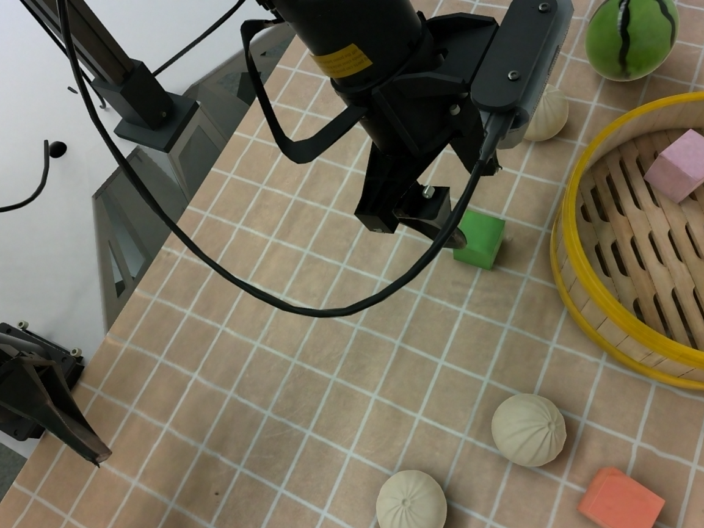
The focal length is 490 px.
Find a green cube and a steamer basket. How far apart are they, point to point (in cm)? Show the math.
Green cube: pixel (490, 227), depth ≈ 40.5 cm
Steamer basket: pixel (582, 280), depth ≈ 35.3 cm
Gap in the image plane ≈ 7.1 cm
Depth gap = 40.5 − 35.3 = 5.2 cm
Straight-line distance = √(gap in the image plane² + depth gap²) = √(7.1² + 5.2²) = 8.8 cm
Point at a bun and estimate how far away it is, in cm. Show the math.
Position in the image: (527, 422)
Edges: (491, 430), (565, 430)
Size in pixels = 565 − 491 = 74 px
Physical size ≈ 5.1 cm
Distance = focal length × physical size ÷ size in pixels = 490 × 5.1 ÷ 74 = 33.8 cm
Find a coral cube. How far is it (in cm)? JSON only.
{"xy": [620, 511], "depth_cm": 32.0}
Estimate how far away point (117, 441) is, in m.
0.422
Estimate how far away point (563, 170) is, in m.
0.450
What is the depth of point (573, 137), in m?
0.461
